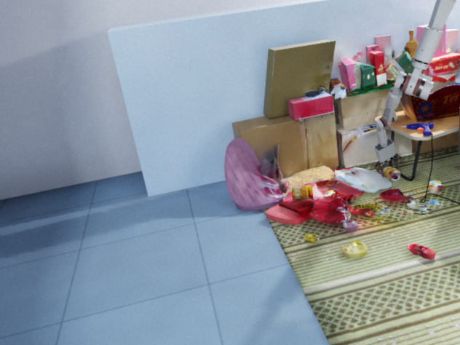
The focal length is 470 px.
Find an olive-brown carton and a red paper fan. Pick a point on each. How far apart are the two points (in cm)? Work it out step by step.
Olive-brown carton: pixel (315, 59), depth ≈ 224.9 cm
Red paper fan: pixel (327, 215), depth ≈ 193.1 cm
Difference in the image plane ≈ 73.0 cm
Depth difference = 224.9 - 193.1 = 31.8 cm
Distance = √(difference in the image plane² + depth difference²) = √(73.0² + 31.8²) = 79.6 cm
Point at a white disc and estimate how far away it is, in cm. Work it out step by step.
Location: (368, 185)
Edges: (334, 172), (390, 187)
Apparent span = √((390 - 334)² + (187 - 172)²) = 58 px
True span ≈ 27.4 cm
Distance from the camera = focal length × true span / apparent span = 470 × 27.4 / 58 = 222.0 cm
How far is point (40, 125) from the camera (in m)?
2.585
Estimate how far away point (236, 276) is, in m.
1.688
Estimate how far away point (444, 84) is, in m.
2.293
